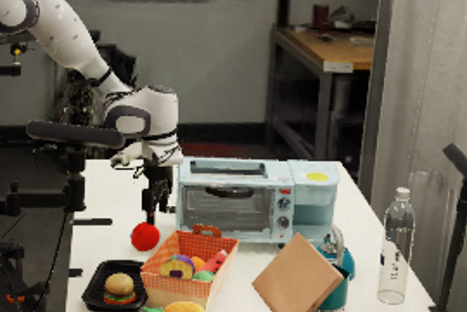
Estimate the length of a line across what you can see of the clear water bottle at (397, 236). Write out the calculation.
Actual size ~ 27.1 cm
Opposite edges: (389, 304), (402, 199)
Size in pixels = sqrt((402 - 389)**2 + (304 - 199)**2) = 106 px
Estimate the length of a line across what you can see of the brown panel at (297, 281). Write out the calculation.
Actual size ~ 18.5 cm
Opposite edges: (269, 310), (323, 256)
Size in pixels = sqrt((323 - 269)**2 + (310 - 256)**2) = 76 px
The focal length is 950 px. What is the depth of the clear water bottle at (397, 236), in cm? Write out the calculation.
Distance from the camera = focal length * actual size / size in pixels = 950 * 27.1 / 106 = 242.9 cm
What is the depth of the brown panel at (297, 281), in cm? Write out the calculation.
Distance from the camera = focal length * actual size / size in pixels = 950 * 18.5 / 76 = 231.2 cm
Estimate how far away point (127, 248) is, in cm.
259.9
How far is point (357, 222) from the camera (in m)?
2.85
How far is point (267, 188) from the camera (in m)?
2.56
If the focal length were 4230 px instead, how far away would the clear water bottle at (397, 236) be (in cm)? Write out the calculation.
Distance from the camera = focal length * actual size / size in pixels = 4230 * 27.1 / 106 = 1081.4 cm
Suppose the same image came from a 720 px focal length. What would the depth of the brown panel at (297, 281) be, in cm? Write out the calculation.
Distance from the camera = focal length * actual size / size in pixels = 720 * 18.5 / 76 = 175.3 cm
